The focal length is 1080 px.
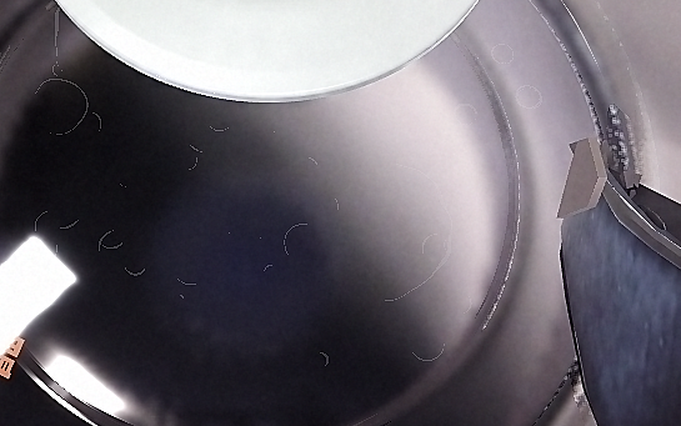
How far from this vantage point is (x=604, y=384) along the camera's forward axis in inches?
3.47

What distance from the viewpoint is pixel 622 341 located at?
84 mm

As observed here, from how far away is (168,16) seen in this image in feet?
0.45

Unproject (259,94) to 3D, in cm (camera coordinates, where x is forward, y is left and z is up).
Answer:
(13.8, 1.0, 1.5)

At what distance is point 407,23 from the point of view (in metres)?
0.14

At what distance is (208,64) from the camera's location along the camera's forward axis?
5.41 inches

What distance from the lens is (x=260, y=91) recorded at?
0.14 meters

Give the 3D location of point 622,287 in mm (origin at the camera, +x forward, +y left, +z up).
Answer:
(84, -21, -5)

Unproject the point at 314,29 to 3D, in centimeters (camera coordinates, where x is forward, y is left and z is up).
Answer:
(14.0, 0.3, 2.4)

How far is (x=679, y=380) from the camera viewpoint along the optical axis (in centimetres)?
7.7

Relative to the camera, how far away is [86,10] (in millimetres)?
138

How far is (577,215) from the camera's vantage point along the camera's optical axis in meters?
0.09
